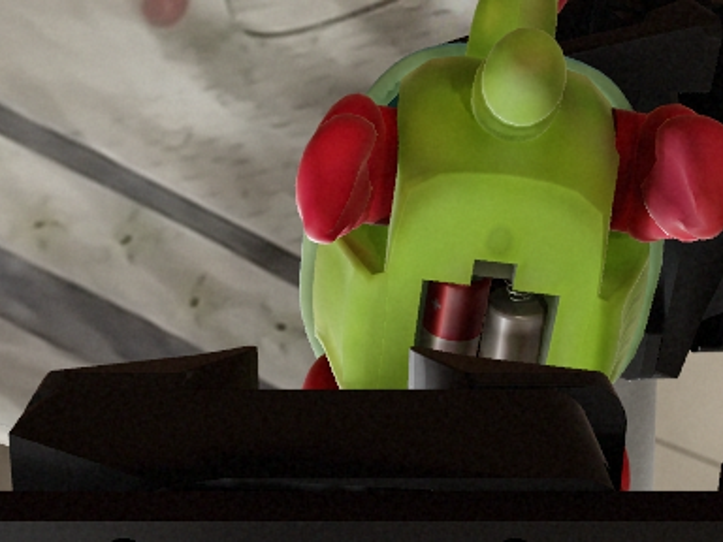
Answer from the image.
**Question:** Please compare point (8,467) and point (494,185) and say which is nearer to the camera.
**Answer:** point (494,185)

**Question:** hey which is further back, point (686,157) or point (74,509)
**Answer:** point (686,157)

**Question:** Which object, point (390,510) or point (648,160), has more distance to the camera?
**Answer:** point (648,160)

